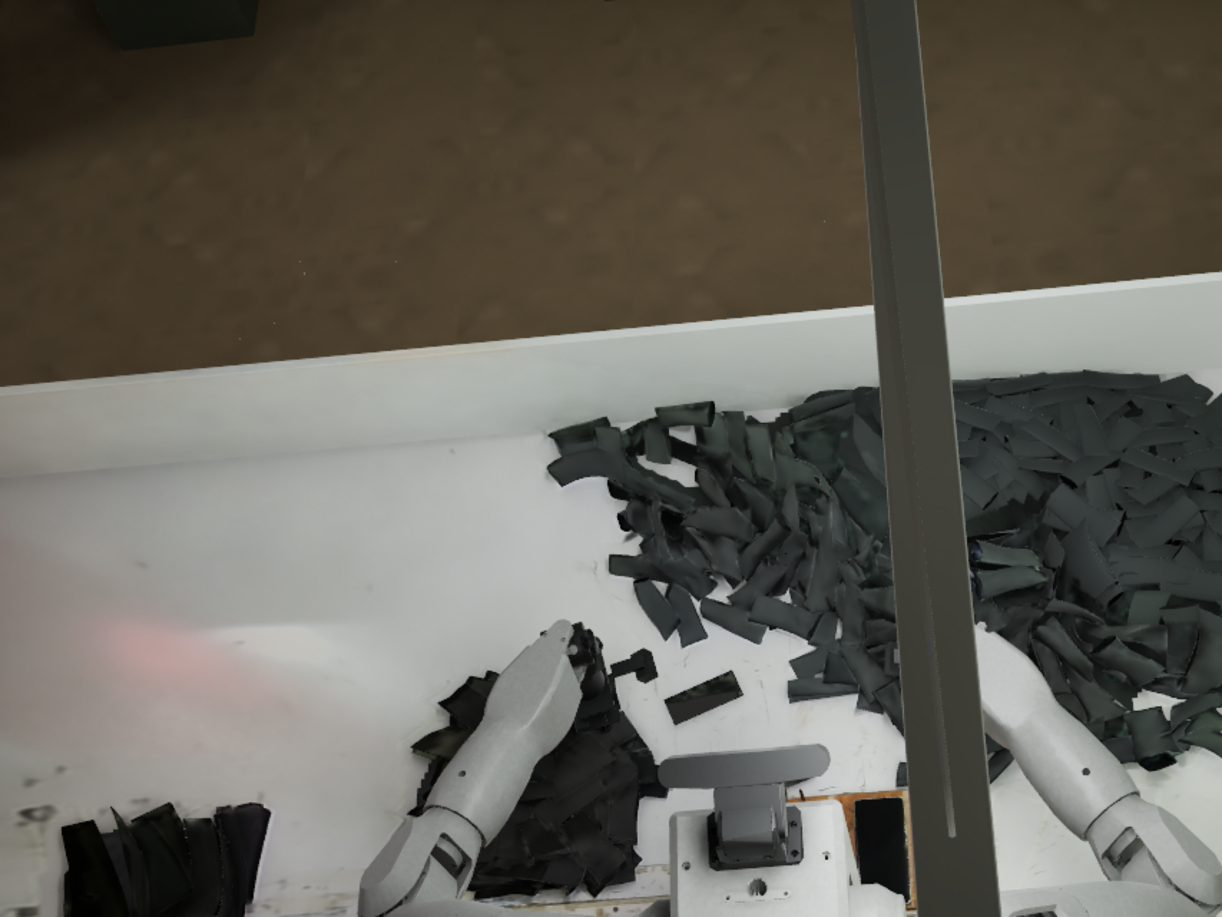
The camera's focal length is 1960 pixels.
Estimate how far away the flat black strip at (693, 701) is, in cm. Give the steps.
True span ≈ 11.5 cm
Edges: (669, 712), (737, 682)
Apparent span = √((737 − 669)² + (712 − 682)²) = 74 px
Distance from the camera = focal length × true span ÷ apparent span = 1960 × 11.5 ÷ 74 = 304.6 cm
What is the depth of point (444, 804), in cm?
252.5
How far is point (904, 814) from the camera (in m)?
2.865
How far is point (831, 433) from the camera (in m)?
3.158
